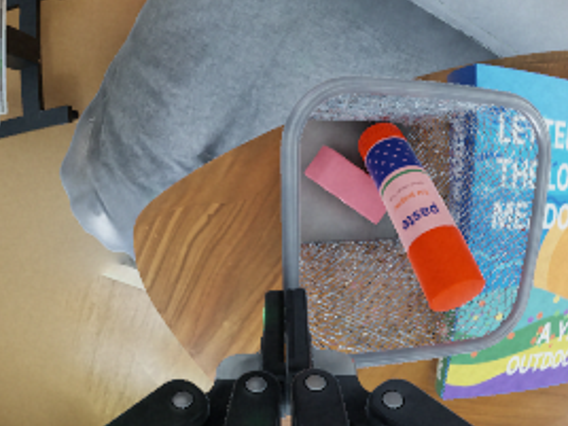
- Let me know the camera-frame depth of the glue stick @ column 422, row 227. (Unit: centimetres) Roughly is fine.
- Roughly 17 centimetres
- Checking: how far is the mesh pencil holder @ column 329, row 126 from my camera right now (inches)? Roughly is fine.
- Roughly 9 inches
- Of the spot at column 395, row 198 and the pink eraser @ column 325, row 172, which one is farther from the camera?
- The pink eraser @ column 325, row 172
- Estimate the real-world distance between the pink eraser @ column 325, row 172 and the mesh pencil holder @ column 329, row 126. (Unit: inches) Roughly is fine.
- Roughly 1 inch
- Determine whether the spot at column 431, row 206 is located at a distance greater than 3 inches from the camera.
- Yep
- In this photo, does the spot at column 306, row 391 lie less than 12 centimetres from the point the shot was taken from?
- Yep
